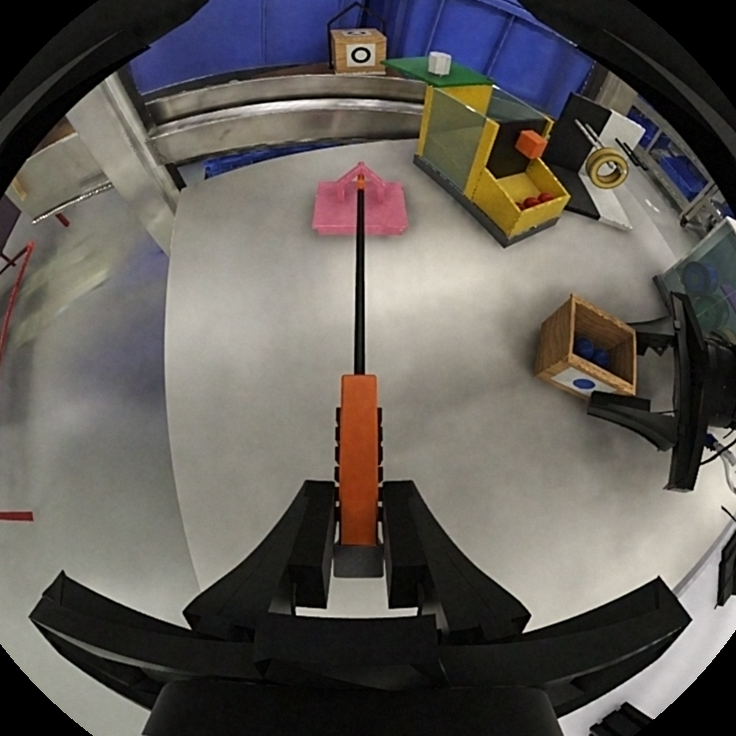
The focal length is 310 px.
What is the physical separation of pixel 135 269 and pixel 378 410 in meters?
1.645

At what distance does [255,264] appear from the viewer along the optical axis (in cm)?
23.0

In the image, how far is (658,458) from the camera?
18.3cm

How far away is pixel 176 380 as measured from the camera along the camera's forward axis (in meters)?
0.199

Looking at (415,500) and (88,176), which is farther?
(88,176)

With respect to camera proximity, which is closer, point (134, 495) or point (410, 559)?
point (410, 559)

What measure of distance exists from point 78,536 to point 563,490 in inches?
64.41

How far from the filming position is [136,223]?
129.7 centimetres

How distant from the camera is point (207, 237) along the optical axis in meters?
0.241

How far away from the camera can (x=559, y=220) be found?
0.847 ft

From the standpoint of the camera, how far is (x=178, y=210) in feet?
0.839

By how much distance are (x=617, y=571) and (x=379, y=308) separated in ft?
0.939

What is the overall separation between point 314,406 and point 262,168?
0.857 ft

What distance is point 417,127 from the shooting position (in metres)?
0.288

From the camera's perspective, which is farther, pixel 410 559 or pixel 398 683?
pixel 410 559

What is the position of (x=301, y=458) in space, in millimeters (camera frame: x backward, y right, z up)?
(-185, -41, -56)

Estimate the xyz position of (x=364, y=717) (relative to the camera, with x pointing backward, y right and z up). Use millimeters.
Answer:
(-17, 0, -34)

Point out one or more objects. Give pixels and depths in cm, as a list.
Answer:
- yellow box (473,143): 19.5 cm
- yellow ring (603,153): 18.1 cm
- rod (366,557): 9.5 cm
